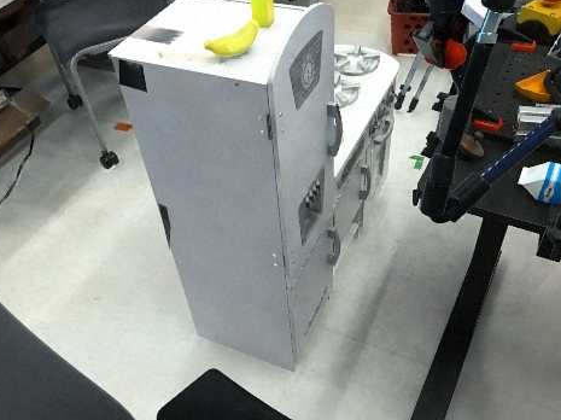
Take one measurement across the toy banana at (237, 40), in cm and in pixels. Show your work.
Actual span ≈ 8.2 cm
Edges: (212, 52), (257, 31)
Span in the image = √((257 - 212)² + (52 - 31)²) = 50 px
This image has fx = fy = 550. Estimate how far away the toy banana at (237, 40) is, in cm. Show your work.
Distance from the camera = focal length × actual span / span in the image = 550 × 8.2 / 50 = 90.2 cm
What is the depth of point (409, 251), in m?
1.645
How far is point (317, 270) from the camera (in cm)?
130.7
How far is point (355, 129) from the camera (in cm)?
134.4
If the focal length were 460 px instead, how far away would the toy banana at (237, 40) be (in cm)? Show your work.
Distance from the camera = focal length × actual span / span in the image = 460 × 8.2 / 50 = 75.4 cm
